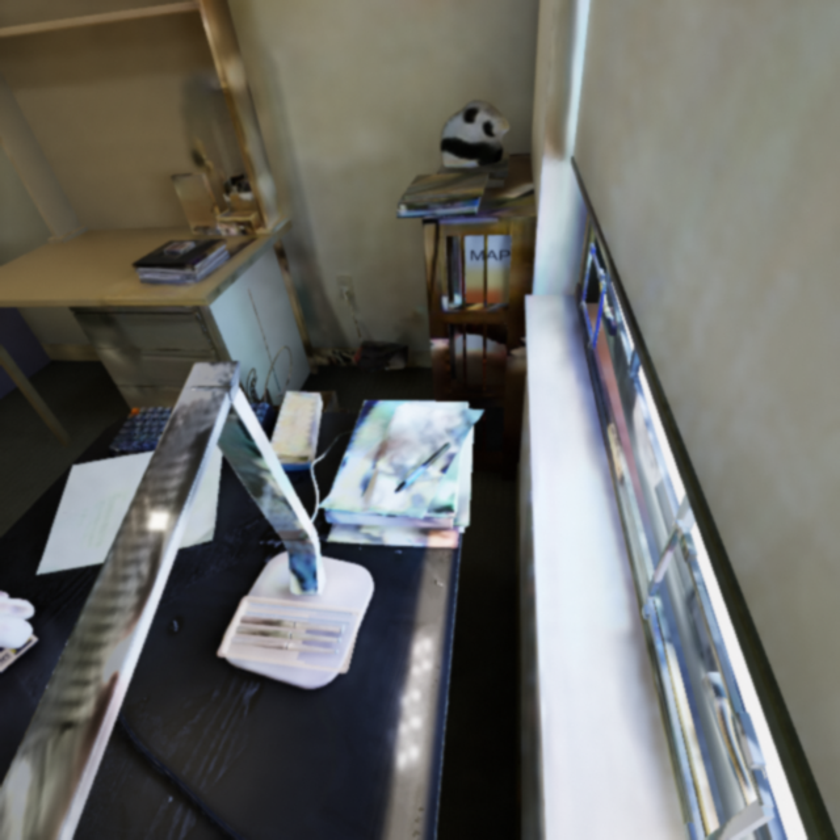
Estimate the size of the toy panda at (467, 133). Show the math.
Actual size ≈ 18.5 cm
Edge pixels: (441, 133), (502, 133)
Apparent size = 502 - 441 = 61 px
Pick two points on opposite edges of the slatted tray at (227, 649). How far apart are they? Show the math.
Actual size ≈ 8.4 cm
Edge pixels: (285, 665), (294, 601)
Apparent size = √((294 - 285)² + (665 - 601)²) = 65 px
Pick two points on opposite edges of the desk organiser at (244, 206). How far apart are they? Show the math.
Actual size ≈ 16.1 cm
Edge pixels: (238, 193), (238, 235)
Apparent size = 235 - 193 = 42 px
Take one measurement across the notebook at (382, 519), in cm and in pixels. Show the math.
Actual size ≈ 20.5 cm
Edge pixels: (325, 516), (452, 523)
Apparent size = √((452 - 325)² + (523 - 516)²) = 127 px
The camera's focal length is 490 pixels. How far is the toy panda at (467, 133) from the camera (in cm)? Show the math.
Distance = focal length × actual size / apparent size = 490 × 18.5 / 61 = 148.6 cm
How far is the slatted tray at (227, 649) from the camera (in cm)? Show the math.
Distance = focal length × actual size / apparent size = 490 × 8.4 / 65 = 63.3 cm
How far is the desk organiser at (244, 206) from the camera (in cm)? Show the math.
Distance = focal length × actual size / apparent size = 490 × 16.1 / 42 = 187.8 cm
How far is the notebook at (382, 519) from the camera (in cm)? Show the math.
Distance = focal length × actual size / apparent size = 490 × 20.5 / 127 = 79.1 cm
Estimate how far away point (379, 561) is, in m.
0.743
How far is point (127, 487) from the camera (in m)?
0.874
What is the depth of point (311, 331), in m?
2.464
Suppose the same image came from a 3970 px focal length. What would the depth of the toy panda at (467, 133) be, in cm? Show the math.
Distance = focal length × actual size / apparent size = 3970 × 18.5 / 61 = 1204.0 cm
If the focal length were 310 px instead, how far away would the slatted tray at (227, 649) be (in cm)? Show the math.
Distance = focal length × actual size / apparent size = 310 × 8.4 / 65 = 40.1 cm
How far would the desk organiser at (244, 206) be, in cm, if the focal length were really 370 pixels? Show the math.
Distance = focal length × actual size / apparent size = 370 × 16.1 / 42 = 141.8 cm
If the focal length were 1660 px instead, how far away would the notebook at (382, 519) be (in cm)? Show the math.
Distance = focal length × actual size / apparent size = 1660 × 20.5 / 127 = 268.0 cm
